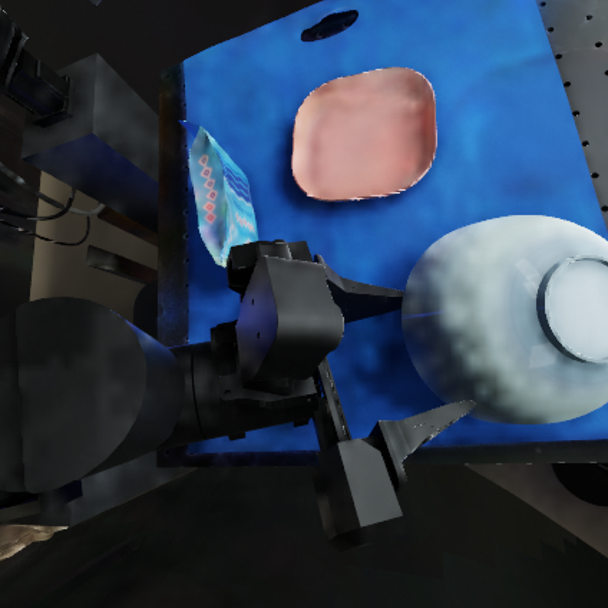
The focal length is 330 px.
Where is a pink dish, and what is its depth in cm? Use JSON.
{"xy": [342, 126], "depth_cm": 34.3}
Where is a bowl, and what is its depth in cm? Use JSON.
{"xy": [509, 284], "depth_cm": 18.0}
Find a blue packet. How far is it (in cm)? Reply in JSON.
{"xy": [214, 178], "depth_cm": 29.3}
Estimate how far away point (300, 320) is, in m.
0.133
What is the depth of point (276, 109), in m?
0.372
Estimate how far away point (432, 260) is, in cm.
22.5
